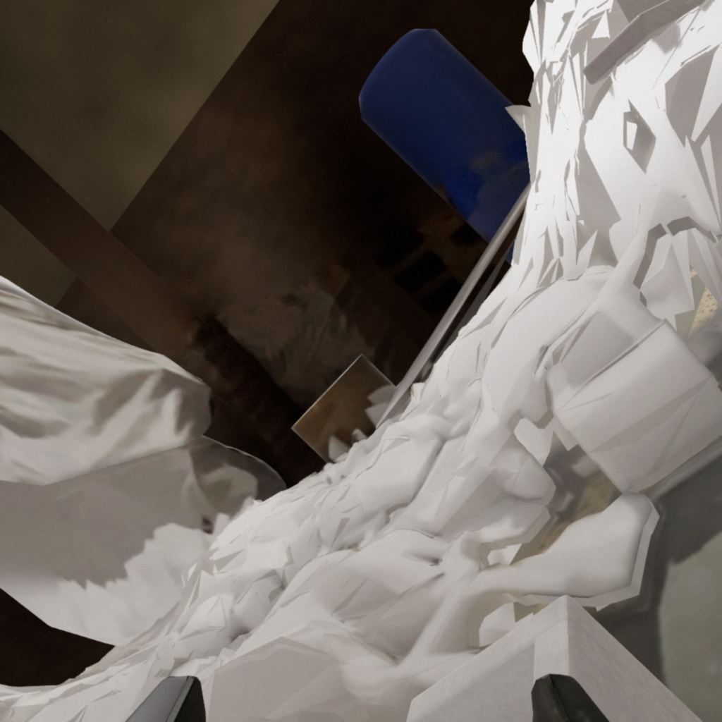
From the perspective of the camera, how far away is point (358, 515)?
3.648 feet

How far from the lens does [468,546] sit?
638mm

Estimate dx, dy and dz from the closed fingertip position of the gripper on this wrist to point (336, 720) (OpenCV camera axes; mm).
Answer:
(-16, 175, 322)

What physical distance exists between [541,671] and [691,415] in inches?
13.49

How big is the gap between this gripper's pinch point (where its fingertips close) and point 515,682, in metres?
0.276

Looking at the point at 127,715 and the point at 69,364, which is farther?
the point at 69,364

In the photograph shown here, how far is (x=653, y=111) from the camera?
519 mm

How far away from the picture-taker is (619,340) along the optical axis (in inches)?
23.21

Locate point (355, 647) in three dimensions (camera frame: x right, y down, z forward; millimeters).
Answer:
(-4, 196, 457)

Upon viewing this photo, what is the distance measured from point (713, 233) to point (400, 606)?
0.394 metres

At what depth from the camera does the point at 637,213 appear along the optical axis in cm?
62.9

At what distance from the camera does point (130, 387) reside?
1.893 m

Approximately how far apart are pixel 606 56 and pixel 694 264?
23.4 centimetres

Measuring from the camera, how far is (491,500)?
2.569 feet

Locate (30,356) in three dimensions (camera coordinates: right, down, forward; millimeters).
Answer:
(-747, -10, 1511)

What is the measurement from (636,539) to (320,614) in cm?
25.6

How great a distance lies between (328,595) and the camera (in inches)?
21.99

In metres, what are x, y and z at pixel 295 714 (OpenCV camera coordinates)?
(-0.041, 0.224, 0.422)

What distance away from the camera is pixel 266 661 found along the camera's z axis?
16.17 inches

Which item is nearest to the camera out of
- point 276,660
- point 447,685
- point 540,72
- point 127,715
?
point 447,685

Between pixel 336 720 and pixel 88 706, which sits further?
pixel 88 706

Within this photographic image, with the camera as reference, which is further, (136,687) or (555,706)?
(136,687)

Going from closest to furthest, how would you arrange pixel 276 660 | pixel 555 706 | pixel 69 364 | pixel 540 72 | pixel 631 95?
1. pixel 555 706
2. pixel 276 660
3. pixel 631 95
4. pixel 540 72
5. pixel 69 364

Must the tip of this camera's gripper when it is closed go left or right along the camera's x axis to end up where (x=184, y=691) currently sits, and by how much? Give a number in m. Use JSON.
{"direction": "left", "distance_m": 0.024}

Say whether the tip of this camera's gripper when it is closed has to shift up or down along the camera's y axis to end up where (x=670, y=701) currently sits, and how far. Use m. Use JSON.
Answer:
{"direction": "down", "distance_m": 0.119}

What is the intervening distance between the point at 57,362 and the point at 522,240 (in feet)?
3.803

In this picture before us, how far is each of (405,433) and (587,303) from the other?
1.574 ft
